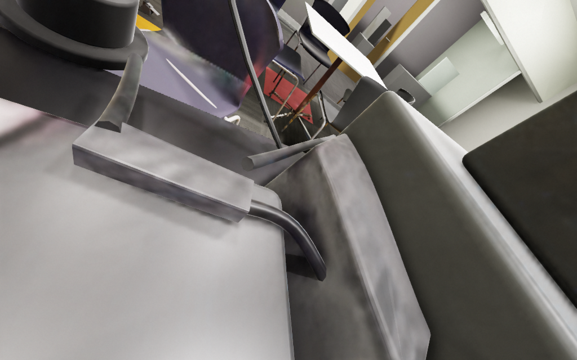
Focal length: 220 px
The distance separating the dark grey chair at (351, 106) and the spot at pixel (455, 289) is roughly 132 centimeters.
Compared with the spot at pixel (233, 174), the spot at pixel (185, 81) is farther from the lens by 73 centimeters.
The actual distance between the spot at pixel (351, 334) and the spot at pixel (520, 244) is close to 8 centimeters.
The distance from the camera to the spot at pixel (351, 334) is 7 centimeters.
In this image, the depth of the dark grey chair at (351, 106) is roughly 127 centimeters.
Looking at the spot at pixel (455, 289) and the spot at pixel (279, 196), what sits nearer the lens is the spot at pixel (455, 289).
